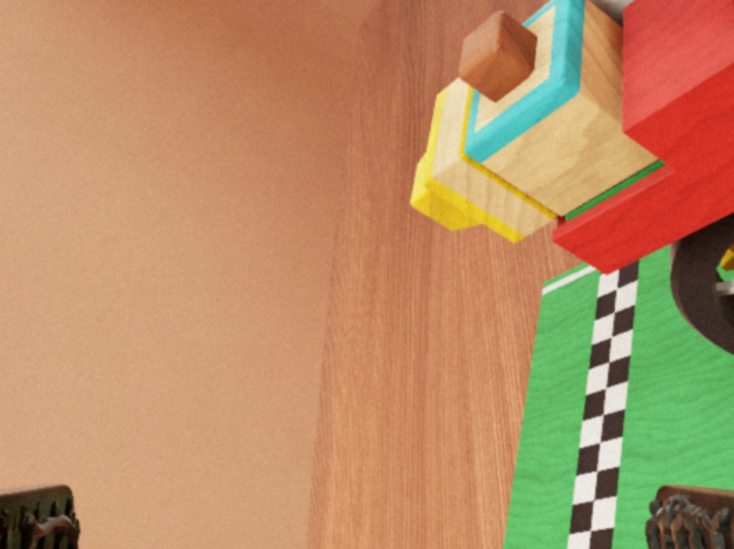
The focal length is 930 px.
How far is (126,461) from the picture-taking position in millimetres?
546

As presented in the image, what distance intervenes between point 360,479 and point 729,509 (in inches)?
19.45

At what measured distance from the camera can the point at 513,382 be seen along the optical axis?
46.7cm

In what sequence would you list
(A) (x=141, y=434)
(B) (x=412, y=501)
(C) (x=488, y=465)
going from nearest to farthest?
1. (C) (x=488, y=465)
2. (B) (x=412, y=501)
3. (A) (x=141, y=434)

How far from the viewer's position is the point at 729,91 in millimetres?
178

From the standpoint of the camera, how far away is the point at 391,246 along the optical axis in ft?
2.251

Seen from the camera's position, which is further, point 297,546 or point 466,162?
point 297,546

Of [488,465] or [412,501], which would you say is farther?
[412,501]

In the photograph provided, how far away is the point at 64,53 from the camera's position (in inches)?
28.99

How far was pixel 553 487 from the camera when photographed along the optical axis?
396mm

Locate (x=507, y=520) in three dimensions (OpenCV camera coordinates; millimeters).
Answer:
(63, 110, 413)

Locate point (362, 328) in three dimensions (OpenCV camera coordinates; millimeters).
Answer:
(-3, 39, 665)

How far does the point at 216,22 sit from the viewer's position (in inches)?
35.29

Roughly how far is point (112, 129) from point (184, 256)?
122 mm

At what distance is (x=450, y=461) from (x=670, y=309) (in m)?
0.155

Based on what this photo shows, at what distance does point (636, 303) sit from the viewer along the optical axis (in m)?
0.403

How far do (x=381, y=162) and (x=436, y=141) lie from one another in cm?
56.8
